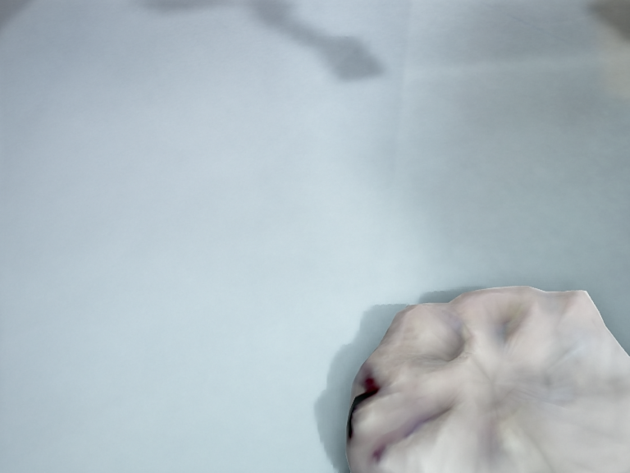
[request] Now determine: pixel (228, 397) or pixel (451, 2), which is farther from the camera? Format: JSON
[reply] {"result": "pixel (451, 2)"}
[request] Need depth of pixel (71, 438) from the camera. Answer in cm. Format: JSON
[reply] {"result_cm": 23.6}
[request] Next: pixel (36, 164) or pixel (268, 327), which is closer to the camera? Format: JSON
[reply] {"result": "pixel (268, 327)"}
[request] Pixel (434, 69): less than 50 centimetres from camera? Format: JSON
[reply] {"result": true}
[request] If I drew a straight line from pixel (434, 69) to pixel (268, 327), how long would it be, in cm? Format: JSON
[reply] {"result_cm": 13.3}
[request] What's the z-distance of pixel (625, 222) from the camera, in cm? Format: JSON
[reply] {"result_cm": 26.1}
